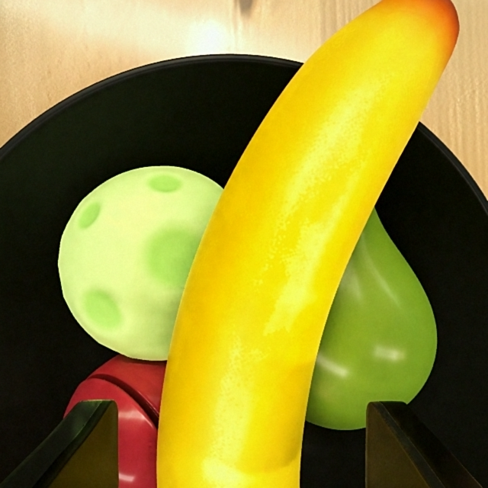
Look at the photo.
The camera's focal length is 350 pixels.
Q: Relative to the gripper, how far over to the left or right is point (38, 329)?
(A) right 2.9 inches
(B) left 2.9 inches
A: B
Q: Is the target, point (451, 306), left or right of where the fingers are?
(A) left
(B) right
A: B
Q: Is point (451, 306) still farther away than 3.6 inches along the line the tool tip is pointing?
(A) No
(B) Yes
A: A
